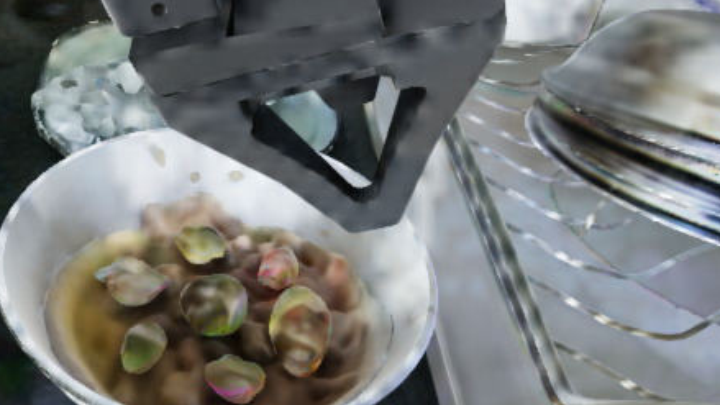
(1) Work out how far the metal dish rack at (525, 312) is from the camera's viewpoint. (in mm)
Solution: 251 millimetres
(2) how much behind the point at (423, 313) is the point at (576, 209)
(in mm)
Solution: 182 millimetres
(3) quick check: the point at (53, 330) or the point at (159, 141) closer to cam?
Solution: The point at (53, 330)
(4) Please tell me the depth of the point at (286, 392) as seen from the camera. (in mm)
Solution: 240 millimetres
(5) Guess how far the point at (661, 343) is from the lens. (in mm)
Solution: 347 millimetres
